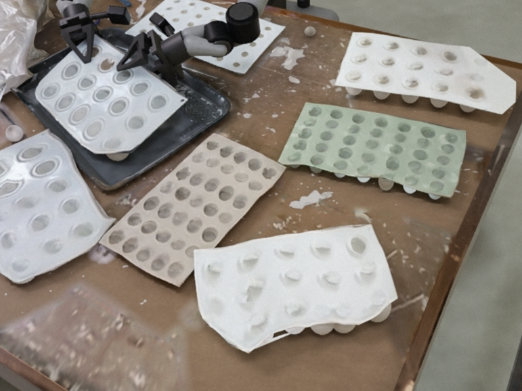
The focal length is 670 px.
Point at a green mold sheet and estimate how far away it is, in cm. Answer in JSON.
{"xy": [416, 166], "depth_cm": 118.0}
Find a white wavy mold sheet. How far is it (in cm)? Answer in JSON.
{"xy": [277, 273], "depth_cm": 100.9}
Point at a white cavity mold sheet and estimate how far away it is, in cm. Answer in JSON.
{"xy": [444, 66], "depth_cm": 133.1}
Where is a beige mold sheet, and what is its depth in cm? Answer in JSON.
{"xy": [199, 180], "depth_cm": 119.2}
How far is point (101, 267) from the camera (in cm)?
110.2
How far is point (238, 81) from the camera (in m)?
1.411
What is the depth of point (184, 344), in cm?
99.6
